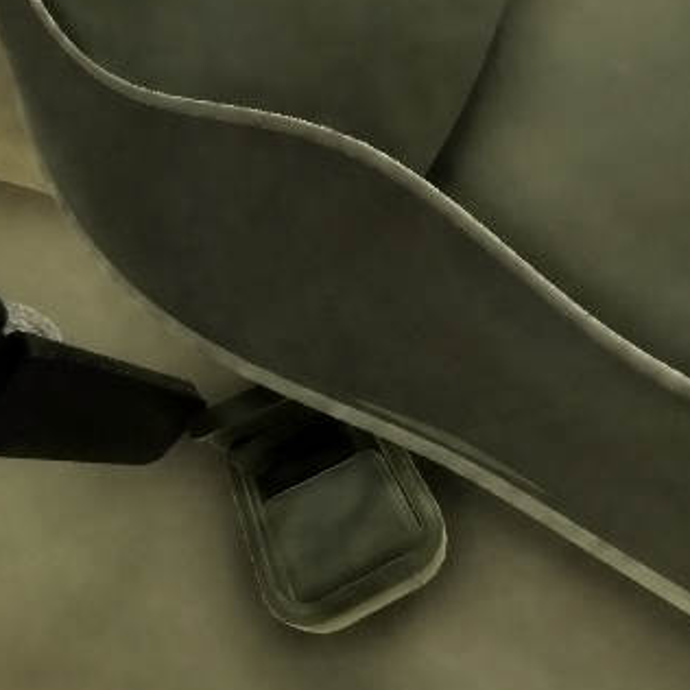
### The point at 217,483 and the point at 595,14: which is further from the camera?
point at 217,483

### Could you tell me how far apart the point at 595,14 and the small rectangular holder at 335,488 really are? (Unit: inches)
4.0

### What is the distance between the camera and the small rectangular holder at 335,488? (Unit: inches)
3.6

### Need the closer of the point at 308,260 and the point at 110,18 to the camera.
point at 308,260

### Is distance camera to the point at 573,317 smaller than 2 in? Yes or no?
no

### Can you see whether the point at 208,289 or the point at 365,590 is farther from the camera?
point at 208,289

